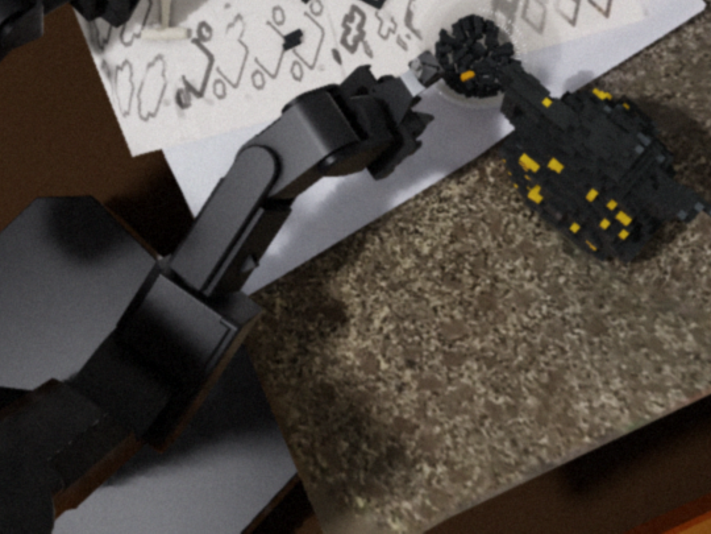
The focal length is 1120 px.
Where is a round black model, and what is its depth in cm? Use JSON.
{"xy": [626, 195], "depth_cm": 113.1}
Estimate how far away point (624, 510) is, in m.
1.93
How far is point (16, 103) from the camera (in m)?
2.09
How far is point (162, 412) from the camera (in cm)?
107.0
